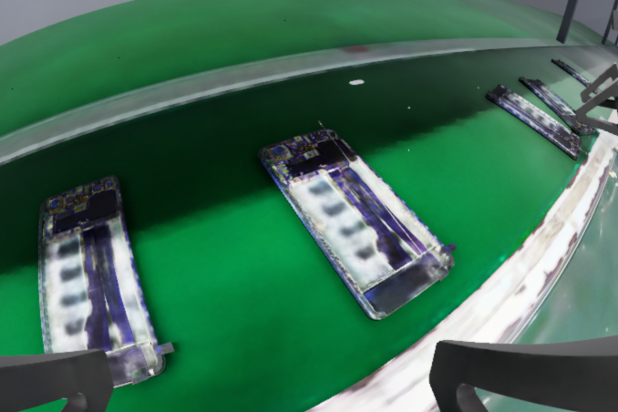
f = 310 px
Input: how far to strafe and how far to raise or lower to aim at the surface at (211,194)
A rough figure will do. Spell it out.
Output: Left by five centimetres, up by four centimetres
Input: What distance lies between the rectangular electronic assembly located at (85,264) and the tips of the gripper? A rough figure will do. Spell it out.
Output: Seventeen centimetres
Input: how do i move the hand so it points straight at the surface at (206,181), left/right and up/down
A rough figure will do. Spell it out.
Output: Left by five centimetres, up by five centimetres
Input: What distance is the surface at (536,297) from the robot's fingertips? A rough figure will do. Spell it out.
Output: Twenty-one centimetres
Input: Robot, how far forward along the tool axis is the surface at (211,194) from your fingertips? A rough figure will do. Spell it out.
Output: Sixteen centimetres
